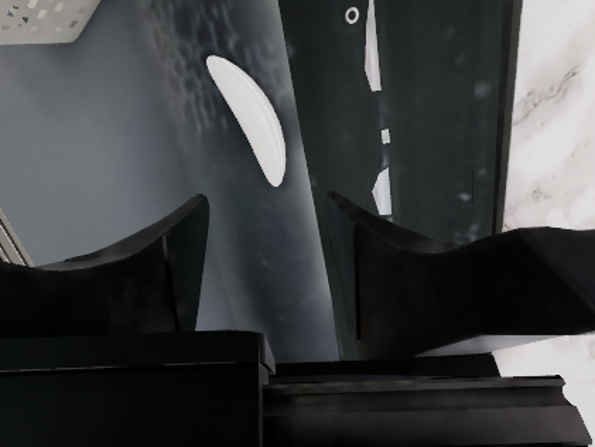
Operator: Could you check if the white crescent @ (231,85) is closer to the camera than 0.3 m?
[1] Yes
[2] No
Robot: [1] Yes
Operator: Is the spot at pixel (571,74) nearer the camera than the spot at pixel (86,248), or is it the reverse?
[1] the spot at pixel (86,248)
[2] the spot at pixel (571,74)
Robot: [2] the spot at pixel (571,74)
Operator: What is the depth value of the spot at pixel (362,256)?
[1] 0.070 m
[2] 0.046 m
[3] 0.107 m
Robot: [3] 0.107 m
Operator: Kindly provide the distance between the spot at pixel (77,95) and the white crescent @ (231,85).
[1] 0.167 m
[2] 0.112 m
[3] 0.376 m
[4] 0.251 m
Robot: [1] 0.167 m
